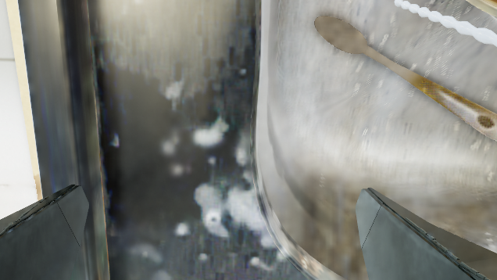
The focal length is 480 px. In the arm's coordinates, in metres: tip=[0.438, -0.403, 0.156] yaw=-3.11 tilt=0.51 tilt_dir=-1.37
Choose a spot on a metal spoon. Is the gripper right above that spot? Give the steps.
Metal spoon: pixel (491, 122)
Where the gripper would land: (247, 102)
Gap right in the image ≈ 0.187 m
Gap up in the image ≈ -0.059 m
Image right, in the arm's axes = (cos(yaw), sin(yaw)) = (cos(-3.11), sin(-3.11)) = (-1.000, -0.032)
Image up, in the arm's axes = (-sin(yaw), cos(yaw)) = (0.032, -1.000)
Move = gap right * image right + gap up * image up = 0.187 * (-1.000, -0.032) + (-0.059) * (0.032, -1.000) = (-0.189, 0.053) m
Goal = tip + move = (0.438, -0.403) + (-0.189, 0.053) = (0.249, -0.350) m
Distance to move = sqrt((-0.189)^2 + 0.053^2) = 0.196 m
Lined up (within 0.02 m)? 0.196 >= 0.02, so no
